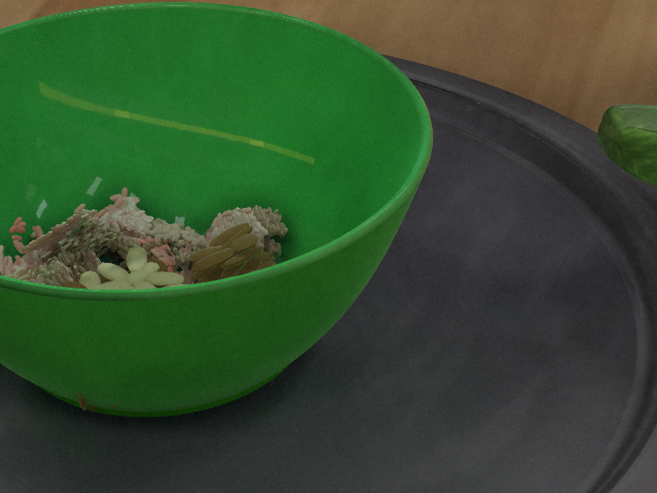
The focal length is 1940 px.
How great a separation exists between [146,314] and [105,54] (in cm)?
14.9

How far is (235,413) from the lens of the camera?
54.5cm

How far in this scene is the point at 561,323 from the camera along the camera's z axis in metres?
0.579

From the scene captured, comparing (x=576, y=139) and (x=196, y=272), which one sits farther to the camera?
(x=576, y=139)

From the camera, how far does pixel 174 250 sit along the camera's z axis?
577 mm

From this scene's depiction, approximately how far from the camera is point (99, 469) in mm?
525

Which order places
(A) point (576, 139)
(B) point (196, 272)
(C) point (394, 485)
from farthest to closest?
(A) point (576, 139) → (B) point (196, 272) → (C) point (394, 485)

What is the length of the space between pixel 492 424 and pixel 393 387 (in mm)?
32

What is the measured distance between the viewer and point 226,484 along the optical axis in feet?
1.706

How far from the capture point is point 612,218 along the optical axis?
0.622 meters

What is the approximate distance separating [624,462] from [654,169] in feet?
0.299

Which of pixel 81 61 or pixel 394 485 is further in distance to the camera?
pixel 81 61

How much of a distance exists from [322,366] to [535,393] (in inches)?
2.45

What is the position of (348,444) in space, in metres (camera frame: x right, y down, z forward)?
(0.006, 0.054, 0.533)

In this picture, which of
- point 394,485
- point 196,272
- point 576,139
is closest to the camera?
point 394,485

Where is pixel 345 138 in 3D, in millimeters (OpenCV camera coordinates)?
(5, -33, 586)

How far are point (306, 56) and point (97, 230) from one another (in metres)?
0.083

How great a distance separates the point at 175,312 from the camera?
480mm

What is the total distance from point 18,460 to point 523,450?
0.138m

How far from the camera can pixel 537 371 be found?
1.839 feet

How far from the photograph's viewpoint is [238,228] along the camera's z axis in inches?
22.65

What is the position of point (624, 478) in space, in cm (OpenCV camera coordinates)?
(7.7, 6.1, 50.9)

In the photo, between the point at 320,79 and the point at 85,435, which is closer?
the point at 85,435
